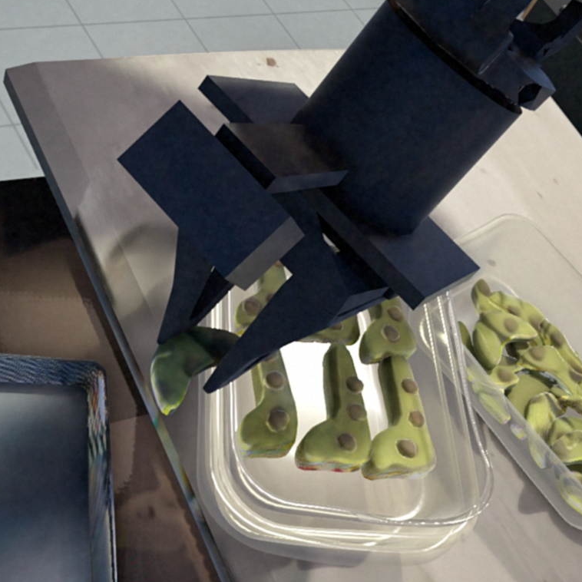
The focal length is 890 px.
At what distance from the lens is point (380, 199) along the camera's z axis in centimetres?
28.2

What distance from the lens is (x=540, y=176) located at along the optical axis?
0.673 meters

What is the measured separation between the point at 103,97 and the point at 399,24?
316mm

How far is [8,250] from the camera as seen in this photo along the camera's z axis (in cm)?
47.1

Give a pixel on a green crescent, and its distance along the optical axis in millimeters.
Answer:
[180, 363], 344 millimeters

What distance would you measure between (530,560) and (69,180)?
12.69 inches

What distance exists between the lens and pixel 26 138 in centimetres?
206.7

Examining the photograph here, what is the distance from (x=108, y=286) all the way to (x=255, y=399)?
111mm

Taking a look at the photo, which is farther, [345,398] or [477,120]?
[345,398]

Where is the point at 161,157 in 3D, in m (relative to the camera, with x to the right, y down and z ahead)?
(-0.032, -0.033, 0.223)

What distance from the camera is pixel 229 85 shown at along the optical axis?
0.975ft

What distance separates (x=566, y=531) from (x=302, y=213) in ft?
0.947

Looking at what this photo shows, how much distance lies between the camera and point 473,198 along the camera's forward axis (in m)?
0.626

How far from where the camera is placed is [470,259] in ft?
1.072

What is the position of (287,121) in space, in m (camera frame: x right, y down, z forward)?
(-0.001, -0.059, 0.308)

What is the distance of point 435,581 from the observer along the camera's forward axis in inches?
17.08

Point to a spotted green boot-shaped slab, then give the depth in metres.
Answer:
(343, 411), 0.416 metres

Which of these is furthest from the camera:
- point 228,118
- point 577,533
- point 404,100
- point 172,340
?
point 577,533

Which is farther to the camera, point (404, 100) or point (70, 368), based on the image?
point (70, 368)
